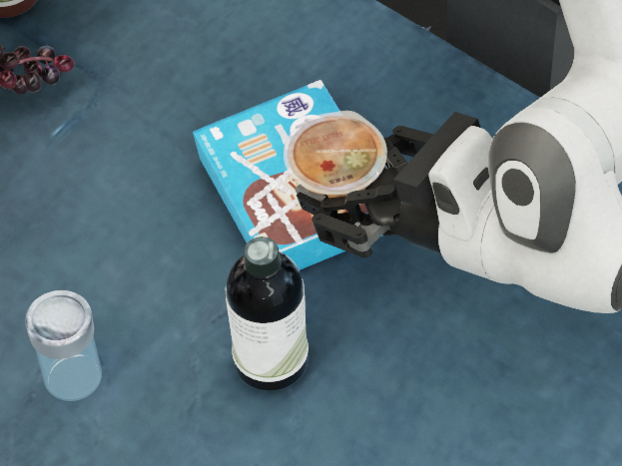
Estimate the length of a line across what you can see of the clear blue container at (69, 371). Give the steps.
Real size: about 5.2 cm
Edge pixels: (42, 379), (99, 364)
Apparent size = sqrt((99 - 42)^2 + (379 - 364)^2) = 59 px
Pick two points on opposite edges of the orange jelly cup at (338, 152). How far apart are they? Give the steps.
Real size: about 9.1 cm
Edge pixels: (288, 171), (382, 136)
Apparent size = sqrt((382 - 288)^2 + (171 - 136)^2) = 100 px
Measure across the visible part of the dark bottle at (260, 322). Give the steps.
Real size: about 6.6 cm
Edge pixels: (229, 326), (305, 318)
Apparent size = sqrt((305 - 229)^2 + (326 - 318)^2) = 76 px
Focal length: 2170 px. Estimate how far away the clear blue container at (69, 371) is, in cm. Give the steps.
Depth = focal length * real size / apparent size = 2170 * 5.2 / 59 = 191.3 cm
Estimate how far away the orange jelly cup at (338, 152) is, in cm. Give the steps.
Depth = focal length * real size / apparent size = 2170 * 9.1 / 100 = 197.5 cm
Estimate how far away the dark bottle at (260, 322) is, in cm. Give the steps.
Depth = focal length * real size / apparent size = 2170 * 6.6 / 76 = 188.4 cm
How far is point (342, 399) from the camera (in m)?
1.951
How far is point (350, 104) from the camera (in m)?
2.143
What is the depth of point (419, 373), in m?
1.970
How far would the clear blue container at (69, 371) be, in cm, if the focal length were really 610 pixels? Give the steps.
Depth = focal length * real size / apparent size = 610 * 5.2 / 59 = 53.8 cm
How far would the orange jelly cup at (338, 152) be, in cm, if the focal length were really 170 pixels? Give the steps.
Depth = focal length * real size / apparent size = 170 * 9.1 / 100 = 15.5 cm
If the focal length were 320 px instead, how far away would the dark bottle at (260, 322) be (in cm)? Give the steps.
Depth = focal length * real size / apparent size = 320 * 6.6 / 76 = 27.8 cm
